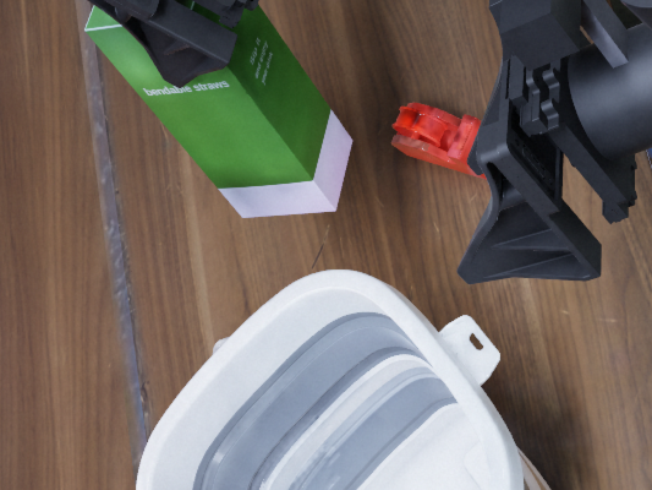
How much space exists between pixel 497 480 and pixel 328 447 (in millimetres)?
241

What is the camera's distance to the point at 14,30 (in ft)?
4.960

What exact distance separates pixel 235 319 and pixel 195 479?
0.837ft

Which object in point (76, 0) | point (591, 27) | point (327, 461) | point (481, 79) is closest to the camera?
point (591, 27)

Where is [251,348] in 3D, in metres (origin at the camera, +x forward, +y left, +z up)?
(0.967, 0.048, -0.066)

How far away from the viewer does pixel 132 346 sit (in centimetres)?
129.2

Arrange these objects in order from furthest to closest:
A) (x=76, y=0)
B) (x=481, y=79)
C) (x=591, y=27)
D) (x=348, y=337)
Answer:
(x=76, y=0)
(x=481, y=79)
(x=348, y=337)
(x=591, y=27)

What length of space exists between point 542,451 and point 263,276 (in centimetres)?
29.9

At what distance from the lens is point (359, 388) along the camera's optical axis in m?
1.024

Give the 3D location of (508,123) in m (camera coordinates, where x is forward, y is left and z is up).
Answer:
(0.684, -0.083, 0.055)

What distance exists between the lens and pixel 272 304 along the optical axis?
0.958 m

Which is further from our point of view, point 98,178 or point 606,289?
point 98,178

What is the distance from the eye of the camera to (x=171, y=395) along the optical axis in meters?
1.251

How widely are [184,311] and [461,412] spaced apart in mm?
299

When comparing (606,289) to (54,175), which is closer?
(606,289)

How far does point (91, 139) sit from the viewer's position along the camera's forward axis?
1.400 metres

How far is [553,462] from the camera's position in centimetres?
104.1

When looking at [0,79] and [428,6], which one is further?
[0,79]

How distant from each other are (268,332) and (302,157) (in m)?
0.114

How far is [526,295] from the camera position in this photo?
1.093m

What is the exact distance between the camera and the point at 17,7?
4.984 ft

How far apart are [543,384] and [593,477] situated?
0.078 meters

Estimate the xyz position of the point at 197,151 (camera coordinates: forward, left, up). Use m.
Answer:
(0.976, 0.083, 0.061)
